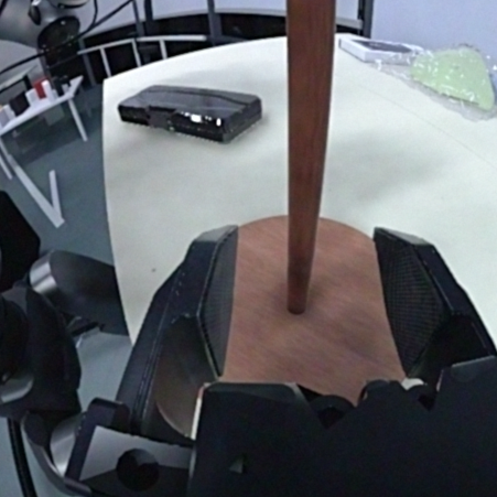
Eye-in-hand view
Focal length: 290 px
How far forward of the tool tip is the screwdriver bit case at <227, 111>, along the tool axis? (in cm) 21.4 centimetres
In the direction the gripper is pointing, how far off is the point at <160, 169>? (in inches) 6.8 inches
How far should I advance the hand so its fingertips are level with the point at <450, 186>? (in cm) 14.0 centimetres
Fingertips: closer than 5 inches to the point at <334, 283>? Yes
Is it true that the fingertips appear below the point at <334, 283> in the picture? No
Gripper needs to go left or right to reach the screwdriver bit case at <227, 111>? Left
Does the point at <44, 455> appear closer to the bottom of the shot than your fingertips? Yes
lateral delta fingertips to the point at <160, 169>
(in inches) 4.9 inches to the left
